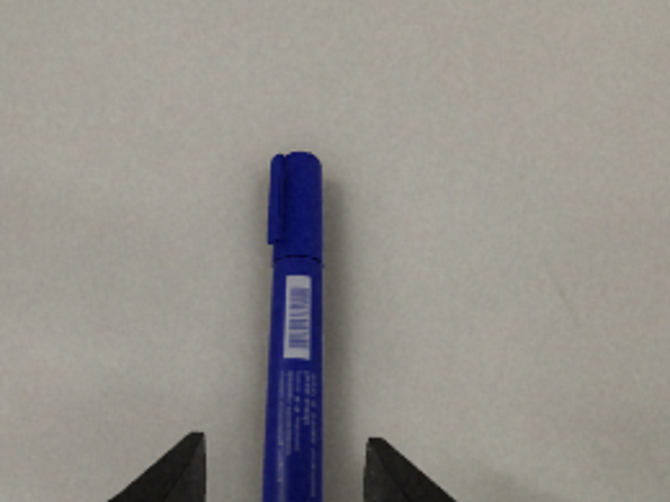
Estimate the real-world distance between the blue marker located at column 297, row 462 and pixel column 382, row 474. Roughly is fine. around 5 cm
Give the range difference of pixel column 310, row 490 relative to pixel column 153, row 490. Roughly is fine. around 6 cm
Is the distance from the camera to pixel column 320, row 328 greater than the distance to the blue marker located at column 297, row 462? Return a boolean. true
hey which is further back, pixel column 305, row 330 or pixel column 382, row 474 pixel column 305, row 330
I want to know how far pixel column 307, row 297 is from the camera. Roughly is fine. around 16 cm
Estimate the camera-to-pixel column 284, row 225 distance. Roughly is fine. around 17 cm
